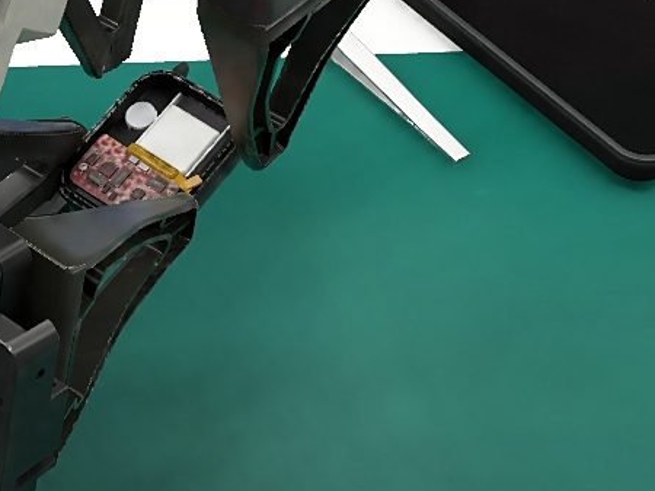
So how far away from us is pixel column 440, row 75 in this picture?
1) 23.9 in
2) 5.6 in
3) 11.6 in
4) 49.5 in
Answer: 1
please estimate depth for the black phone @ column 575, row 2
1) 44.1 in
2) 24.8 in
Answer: 2
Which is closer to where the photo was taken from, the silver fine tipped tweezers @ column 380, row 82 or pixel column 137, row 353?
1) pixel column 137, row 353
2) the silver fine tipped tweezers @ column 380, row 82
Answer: 1
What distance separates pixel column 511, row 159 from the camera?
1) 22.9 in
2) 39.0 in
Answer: 1
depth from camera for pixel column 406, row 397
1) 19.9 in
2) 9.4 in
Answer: 1
